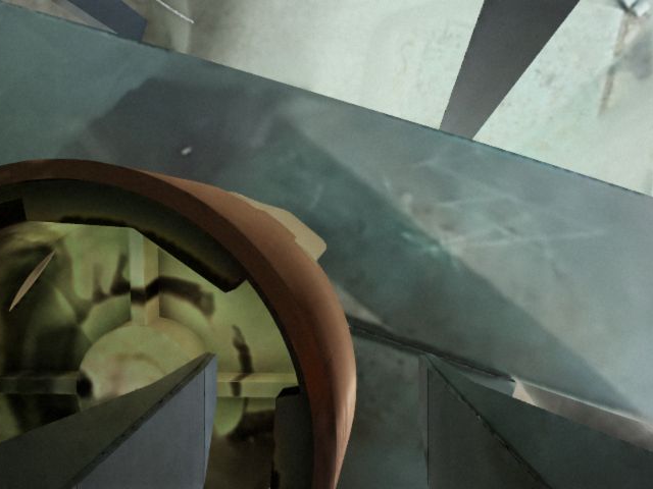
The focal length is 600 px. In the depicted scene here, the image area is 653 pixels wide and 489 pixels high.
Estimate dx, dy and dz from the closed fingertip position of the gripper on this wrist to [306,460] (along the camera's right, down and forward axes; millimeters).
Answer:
(-3, 12, 2)

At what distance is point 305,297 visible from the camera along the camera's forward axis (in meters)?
0.148

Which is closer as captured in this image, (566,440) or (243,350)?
(566,440)

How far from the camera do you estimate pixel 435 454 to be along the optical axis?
11.8 centimetres

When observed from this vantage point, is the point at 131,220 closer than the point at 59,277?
Yes

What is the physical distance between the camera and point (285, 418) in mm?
141

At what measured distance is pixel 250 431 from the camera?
0.195 metres

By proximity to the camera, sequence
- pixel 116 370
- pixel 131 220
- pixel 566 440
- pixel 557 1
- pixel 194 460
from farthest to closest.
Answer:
pixel 557 1
pixel 116 370
pixel 131 220
pixel 194 460
pixel 566 440

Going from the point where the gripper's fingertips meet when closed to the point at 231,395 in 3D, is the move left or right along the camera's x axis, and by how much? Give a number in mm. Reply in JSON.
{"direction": "left", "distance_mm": 28}

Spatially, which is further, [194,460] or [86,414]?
[194,460]

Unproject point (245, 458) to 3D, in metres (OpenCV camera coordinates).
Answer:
(-0.027, 0.070, 0.196)

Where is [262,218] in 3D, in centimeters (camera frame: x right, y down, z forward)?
(-1.9, -0.8, 17.7)

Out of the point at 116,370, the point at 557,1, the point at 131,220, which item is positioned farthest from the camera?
the point at 557,1

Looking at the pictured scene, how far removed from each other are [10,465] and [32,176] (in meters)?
0.087

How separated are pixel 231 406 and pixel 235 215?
76mm

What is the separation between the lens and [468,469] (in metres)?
0.095

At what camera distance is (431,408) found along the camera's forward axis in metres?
0.122

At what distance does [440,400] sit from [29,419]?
15.7 centimetres

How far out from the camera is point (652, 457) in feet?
0.240

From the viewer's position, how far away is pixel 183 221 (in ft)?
0.469

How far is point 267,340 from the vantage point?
19.4 cm

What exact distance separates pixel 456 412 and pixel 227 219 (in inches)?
2.65

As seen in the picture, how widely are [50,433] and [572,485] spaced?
0.226 ft

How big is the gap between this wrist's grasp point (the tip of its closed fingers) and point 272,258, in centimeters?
3.8

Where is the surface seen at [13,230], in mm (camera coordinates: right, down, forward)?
(-91, -4, 175)

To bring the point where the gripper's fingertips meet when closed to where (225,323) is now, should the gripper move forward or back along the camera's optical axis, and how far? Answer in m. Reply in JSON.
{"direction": "forward", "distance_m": 0.056}
